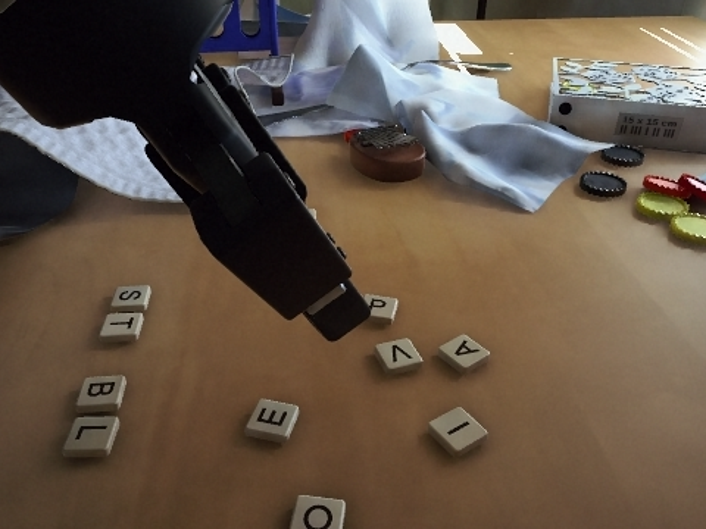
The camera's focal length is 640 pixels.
From where the picture was taken, the letter tile seen at <462, 347> is about 31.2cm away.
Between the yellow disc seen at <644, 204> and the crumpled cloth seen at <509, 146>, the distance is 11.0cm.
The distance from pixel <256, 475> to the white box seen at <587, 115> is 41.1cm.
